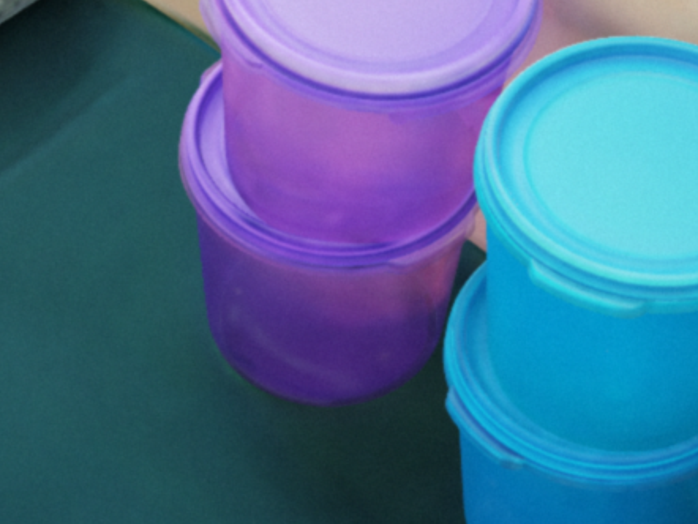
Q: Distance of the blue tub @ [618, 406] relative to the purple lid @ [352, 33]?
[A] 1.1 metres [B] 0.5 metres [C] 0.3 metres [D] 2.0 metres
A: C
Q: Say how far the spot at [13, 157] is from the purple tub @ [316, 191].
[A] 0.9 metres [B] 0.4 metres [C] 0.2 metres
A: B
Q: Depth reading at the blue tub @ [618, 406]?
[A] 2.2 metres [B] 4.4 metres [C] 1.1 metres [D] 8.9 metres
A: A
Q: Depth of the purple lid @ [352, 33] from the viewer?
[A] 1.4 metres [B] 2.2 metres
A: B
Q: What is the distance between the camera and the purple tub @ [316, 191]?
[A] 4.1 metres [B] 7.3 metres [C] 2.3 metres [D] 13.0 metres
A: C
